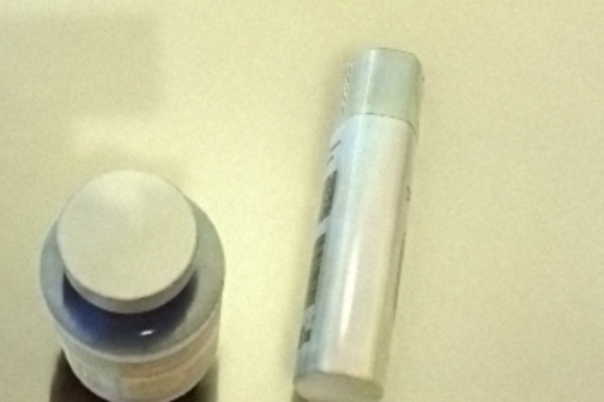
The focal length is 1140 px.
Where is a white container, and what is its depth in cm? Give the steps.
Location: (370, 192)
Opposite edges: (311, 255), (401, 267)
Size in pixels = sqrt((401 - 311)^2 + (267 - 255)^2) = 91 px
True size ≈ 3.0 cm
Depth = focal length * true size / size in pixels = 1140 * 3.0 / 91 = 37.6 cm
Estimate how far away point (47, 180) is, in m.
0.43
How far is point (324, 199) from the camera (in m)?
0.39
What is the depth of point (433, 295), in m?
0.41
